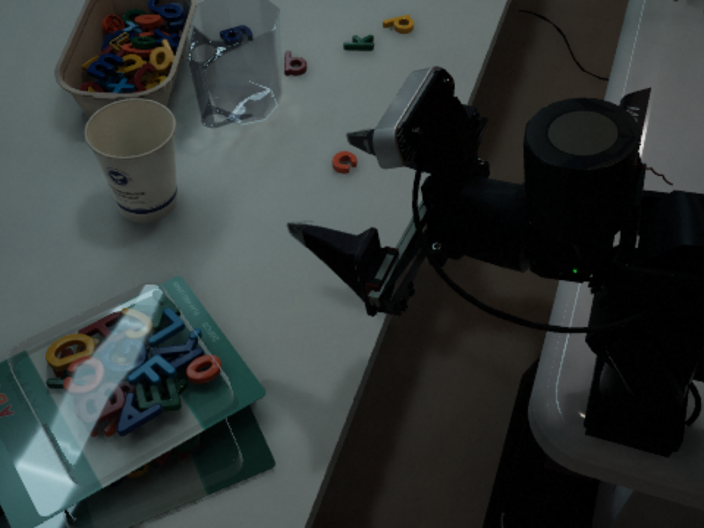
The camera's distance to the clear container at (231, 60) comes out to 80.4 centimeters.
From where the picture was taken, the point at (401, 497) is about 141.9 centimeters away.
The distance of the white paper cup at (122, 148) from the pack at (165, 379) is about 24.8 centimeters.
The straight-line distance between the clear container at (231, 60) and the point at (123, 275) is 21.4 centimeters.
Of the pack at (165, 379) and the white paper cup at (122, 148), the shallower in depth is the pack.
